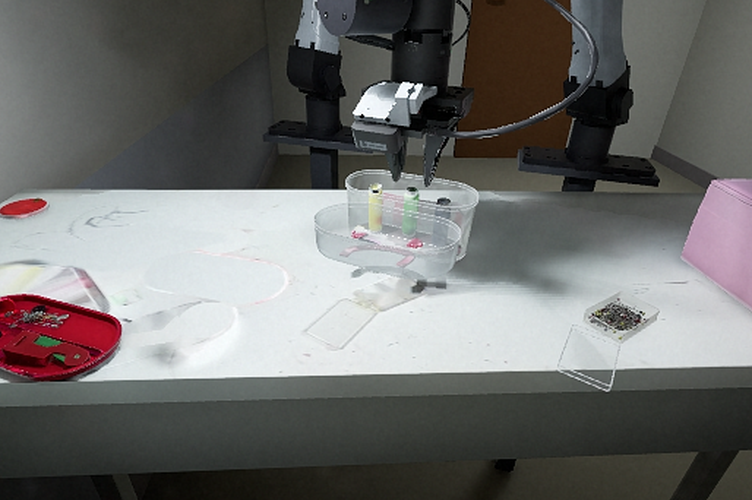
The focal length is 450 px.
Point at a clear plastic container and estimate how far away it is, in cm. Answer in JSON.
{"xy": [386, 249], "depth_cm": 39.1}
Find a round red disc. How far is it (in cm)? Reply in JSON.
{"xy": [35, 205], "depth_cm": 56.3}
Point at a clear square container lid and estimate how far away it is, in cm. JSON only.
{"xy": [581, 363], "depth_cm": 35.8}
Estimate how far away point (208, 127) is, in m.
1.568
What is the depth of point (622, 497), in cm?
106.6
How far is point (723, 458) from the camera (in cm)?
84.2
